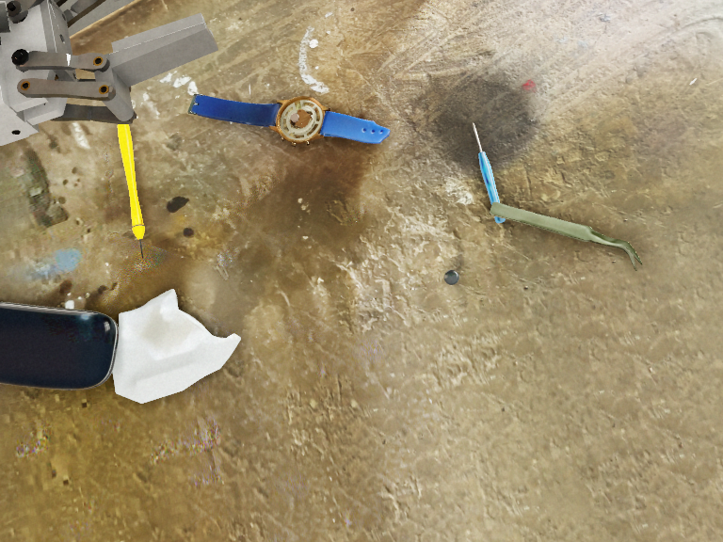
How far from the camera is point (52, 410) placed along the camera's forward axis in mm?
591

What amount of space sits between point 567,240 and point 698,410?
14.1 cm

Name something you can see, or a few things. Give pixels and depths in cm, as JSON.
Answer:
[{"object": "green tweezers", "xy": [523, 215], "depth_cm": 55.5}, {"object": "white tissue", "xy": [173, 358], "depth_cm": 58.2}, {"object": "yellow screwdriver", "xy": [137, 218], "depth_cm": 61.3}, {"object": "light blue screwdriver", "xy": [490, 181], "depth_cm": 56.9}, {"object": "watch", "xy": [369, 135], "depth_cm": 59.8}, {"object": "glossy black case", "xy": [28, 351], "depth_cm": 57.4}]

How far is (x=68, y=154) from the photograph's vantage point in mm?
650

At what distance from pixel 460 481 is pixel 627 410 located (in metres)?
0.119

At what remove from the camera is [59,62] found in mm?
452

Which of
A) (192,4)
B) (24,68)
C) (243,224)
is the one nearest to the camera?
(24,68)

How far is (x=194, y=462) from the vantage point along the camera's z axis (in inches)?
22.12

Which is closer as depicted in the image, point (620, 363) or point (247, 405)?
point (620, 363)

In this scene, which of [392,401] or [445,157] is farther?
[445,157]

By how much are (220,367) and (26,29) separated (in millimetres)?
258

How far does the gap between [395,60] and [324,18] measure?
0.238 feet

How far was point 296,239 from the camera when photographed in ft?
1.950

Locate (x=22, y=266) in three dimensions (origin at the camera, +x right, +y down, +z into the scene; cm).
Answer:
(-27.1, -0.3, 62.9)

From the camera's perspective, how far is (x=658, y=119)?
56.8cm

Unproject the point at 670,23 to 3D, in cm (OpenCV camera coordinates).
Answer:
(23.0, -18.4, 58.6)

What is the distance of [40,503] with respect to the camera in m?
0.572

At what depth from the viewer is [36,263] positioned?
0.628m
